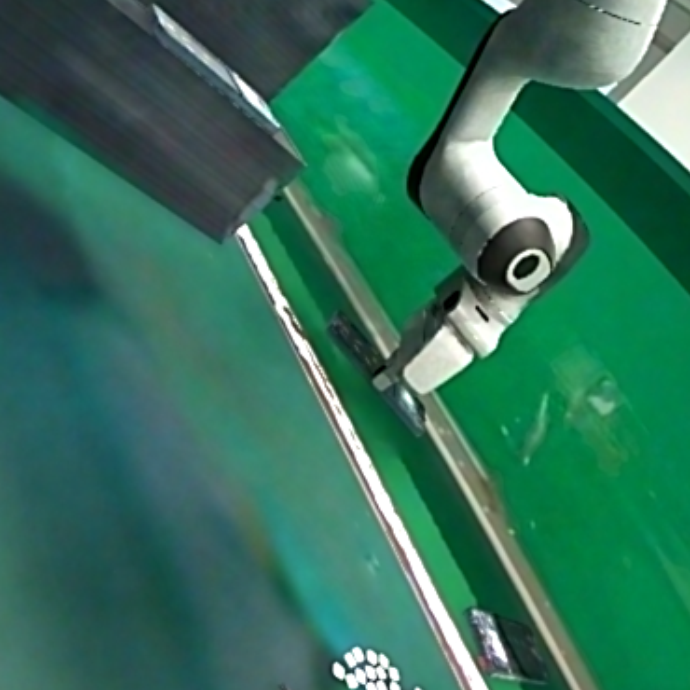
whats closer to the camera the dark phone @ (403, 409) or the surface at (523, 235)
(A) the surface at (523, 235)
(B) the dark phone @ (403, 409)
(A) the surface at (523, 235)
whats closer to the camera the surface at (439, 181) or the surface at (131, 4)
(A) the surface at (131, 4)
(B) the surface at (439, 181)
(A) the surface at (131, 4)
whats closer to the camera the surface at (144, 81) or the surface at (564, 45)
(A) the surface at (564, 45)
(B) the surface at (144, 81)
(A) the surface at (564, 45)
whats closer to the camera the surface at (489, 618) or the surface at (530, 209)
(A) the surface at (530, 209)
(B) the surface at (489, 618)
(A) the surface at (530, 209)
